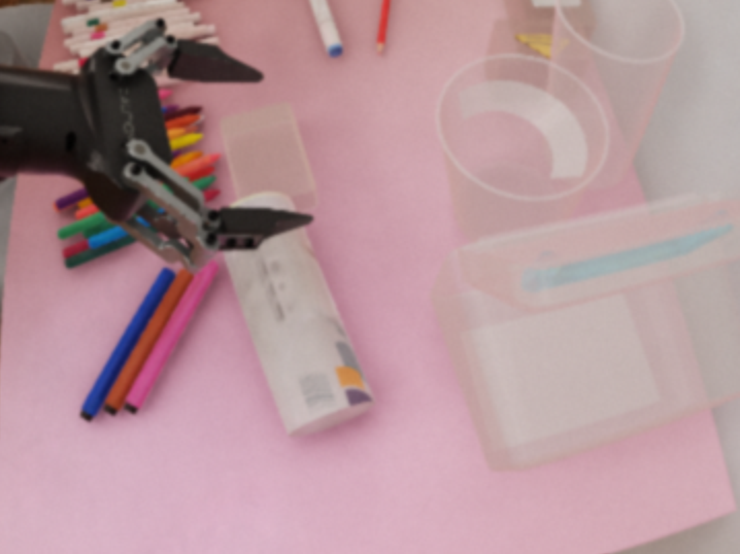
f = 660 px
Prompt: How far from pixel (229,77) is the clear container at (489,122) in inches?
Response: About 8.4 inches

Prompt: How far is the clear storage box at (549,301) away from the white tube at (281,307) in inches?
Response: About 8.3 inches

Prompt: How far from pixel (320,394) is pixel (13,91) in inches?
Response: About 9.8 inches

Prompt: Please tell me the depth of the clear storage box at (549,301) as seen from the camera. Use inches.
Response: About 10.2 inches

Prompt: distance from pixel (266,268) to pixel (69,27) in inches?
Response: About 14.3 inches

Prompt: please estimate depth for the white tube at (281,307)
Use inches.
Response: About 16.7 inches

